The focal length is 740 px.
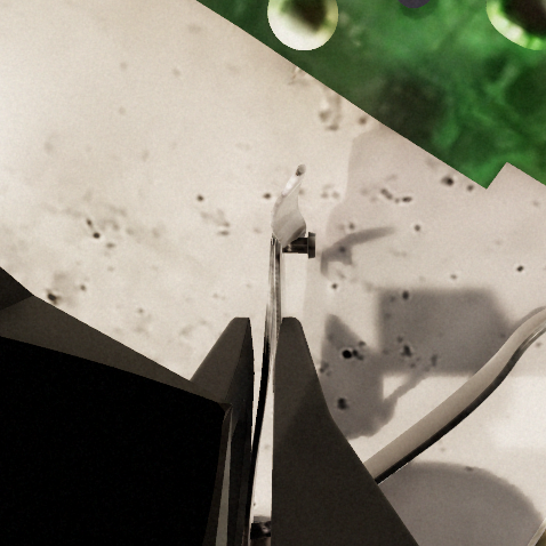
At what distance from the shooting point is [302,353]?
119 millimetres

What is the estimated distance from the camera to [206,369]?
11.5 cm

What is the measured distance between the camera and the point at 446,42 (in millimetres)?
136

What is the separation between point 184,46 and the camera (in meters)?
0.142

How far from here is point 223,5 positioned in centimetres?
13.6

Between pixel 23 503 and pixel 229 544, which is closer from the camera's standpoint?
pixel 23 503

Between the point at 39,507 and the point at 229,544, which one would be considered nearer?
the point at 39,507

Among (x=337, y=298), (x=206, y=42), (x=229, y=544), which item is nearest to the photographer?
(x=229, y=544)

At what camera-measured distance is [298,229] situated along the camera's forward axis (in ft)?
0.400

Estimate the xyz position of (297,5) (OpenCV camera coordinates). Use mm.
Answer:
(5, -49, 135)

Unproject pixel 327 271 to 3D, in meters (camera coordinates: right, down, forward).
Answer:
(0.012, 0.000, 0.161)

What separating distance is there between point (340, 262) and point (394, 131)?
30mm

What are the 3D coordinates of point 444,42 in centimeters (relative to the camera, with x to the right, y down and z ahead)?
(3.2, -4.3, 13.6)

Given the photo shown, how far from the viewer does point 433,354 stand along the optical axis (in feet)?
0.552

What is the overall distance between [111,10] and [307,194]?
0.051 meters

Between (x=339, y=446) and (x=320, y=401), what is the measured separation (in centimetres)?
1.2

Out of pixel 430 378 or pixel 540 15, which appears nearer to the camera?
pixel 540 15

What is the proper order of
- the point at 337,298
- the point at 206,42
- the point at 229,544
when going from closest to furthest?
the point at 229,544, the point at 206,42, the point at 337,298

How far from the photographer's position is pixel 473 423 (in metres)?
0.176

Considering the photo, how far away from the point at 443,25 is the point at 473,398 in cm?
6.9

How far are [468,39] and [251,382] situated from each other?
75mm

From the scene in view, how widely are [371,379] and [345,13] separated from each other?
0.082 meters

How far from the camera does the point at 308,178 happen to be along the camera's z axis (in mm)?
152
